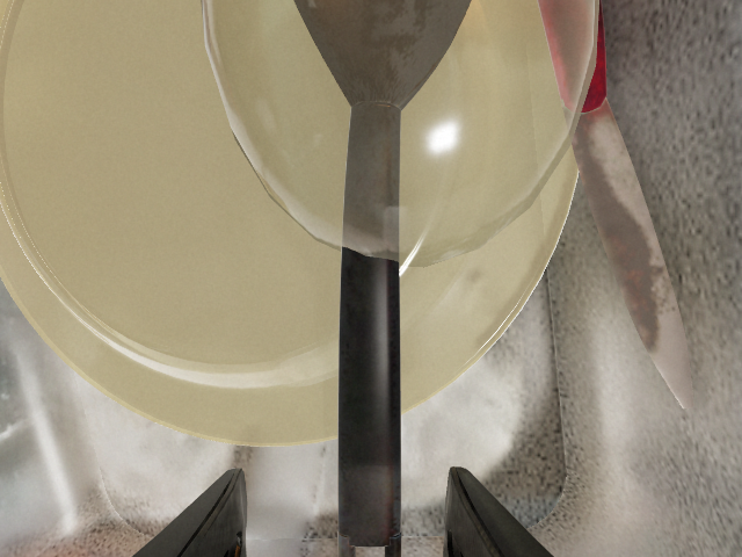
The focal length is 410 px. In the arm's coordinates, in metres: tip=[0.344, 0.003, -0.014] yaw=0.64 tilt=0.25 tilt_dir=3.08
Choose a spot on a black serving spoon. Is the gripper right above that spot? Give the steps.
Black serving spoon: pixel (366, 426)
Where the gripper would land: (367, 421)
Error right in the picture ≈ 0.000 m
Error up in the picture ≈ -0.002 m
Picture right, in the arm's axes = (cos(yaw), sin(yaw)) = (cos(0.64), sin(0.64)) = (0.802, 0.597)
Picture up, in the arm's axes = (-sin(yaw), cos(yaw)) = (-0.597, 0.802)
Move = error right × picture right + error up × picture up = 0.000 × (0.802, 0.597) + (-0.002) × (-0.597, 0.802) = (0.001, -0.002) m
Goal = tip + move = (0.344, 0.003) + (0.001, -0.002) = (0.345, 0.001) m
Length of the move = √(0.001² + (-0.002)²) = 0.002 m
Lined up (within 0.02 m)? 0.002 < 0.02, so yes
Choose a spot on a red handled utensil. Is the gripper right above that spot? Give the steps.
Red handled utensil: pixel (612, 187)
Where the gripper would land: (367, 421)
Error right in the picture ≈ 0.068 m
Error up in the picture ≈ 0.071 m
Picture right, in the arm's axes = (cos(yaw), sin(yaw)) = (cos(0.64), sin(0.64)) = (0.802, 0.597)
Picture up, in the arm's axes = (-sin(yaw), cos(yaw)) = (-0.597, 0.802)
Move = error right × picture right + error up × picture up = 0.068 × (0.802, 0.597) + 0.071 × (-0.597, 0.802) = (0.012, 0.098) m
Goal = tip + move = (0.344, 0.003) + (0.012, 0.098) = (0.356, 0.101) m
Length of the move = √(0.012² + 0.098²) = 0.099 m
Lined up (within 0.02 m)? 0.099 ≥ 0.02, so no
